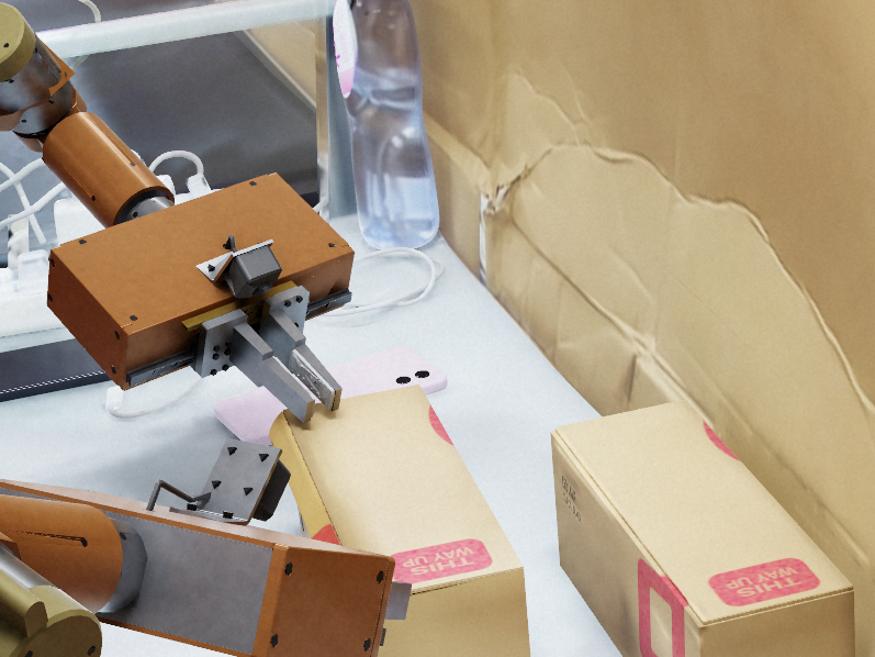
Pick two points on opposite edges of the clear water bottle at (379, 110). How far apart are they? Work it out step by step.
Physical span: about 5.5 cm
Endpoints: (348, 114), (422, 105)
Apparent span = sqrt((422 - 348)^2 + (114 - 105)^2) = 75 px
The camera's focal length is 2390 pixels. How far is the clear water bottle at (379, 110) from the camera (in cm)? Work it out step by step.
Distance = focal length * physical span / apparent span = 2390 * 5.5 / 75 = 175.3 cm
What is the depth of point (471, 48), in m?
1.67
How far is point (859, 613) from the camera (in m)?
1.17
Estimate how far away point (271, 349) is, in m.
1.33
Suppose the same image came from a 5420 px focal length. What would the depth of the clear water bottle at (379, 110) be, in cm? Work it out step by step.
Distance = focal length * physical span / apparent span = 5420 * 5.5 / 75 = 397.5 cm
